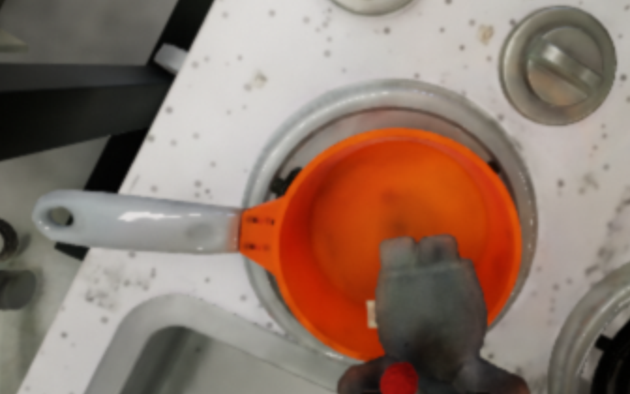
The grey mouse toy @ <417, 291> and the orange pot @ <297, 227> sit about 6.6 centimeters from each other.
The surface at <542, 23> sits 16.8 centimeters from the camera.
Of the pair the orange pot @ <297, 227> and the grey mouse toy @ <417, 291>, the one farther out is the orange pot.
